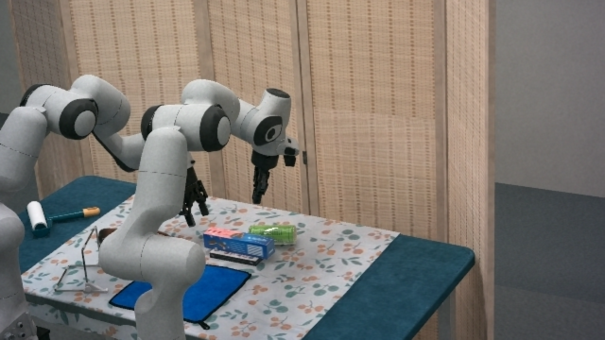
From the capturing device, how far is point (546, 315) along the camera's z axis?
440.3cm

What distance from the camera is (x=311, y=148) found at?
380.0 centimetres

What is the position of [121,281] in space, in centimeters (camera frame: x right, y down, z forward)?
(-50.5, 31.2, 334.0)

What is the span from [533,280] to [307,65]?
4.940ft

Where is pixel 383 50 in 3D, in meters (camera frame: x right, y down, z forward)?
(0.241, -0.356, 3.565)

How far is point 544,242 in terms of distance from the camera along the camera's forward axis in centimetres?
492.7

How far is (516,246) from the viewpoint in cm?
491.1

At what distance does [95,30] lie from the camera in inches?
157.94

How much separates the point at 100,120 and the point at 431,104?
1.023 metres

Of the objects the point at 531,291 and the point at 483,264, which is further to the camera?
the point at 531,291

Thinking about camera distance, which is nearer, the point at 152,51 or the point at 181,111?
the point at 181,111

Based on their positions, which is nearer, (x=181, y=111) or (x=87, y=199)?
(x=181, y=111)

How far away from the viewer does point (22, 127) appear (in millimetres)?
2915

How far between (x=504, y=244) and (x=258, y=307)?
6.572ft

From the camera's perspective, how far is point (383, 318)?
3.083 m

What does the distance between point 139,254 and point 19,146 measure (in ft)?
1.523

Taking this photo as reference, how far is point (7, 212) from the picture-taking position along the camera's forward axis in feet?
9.521
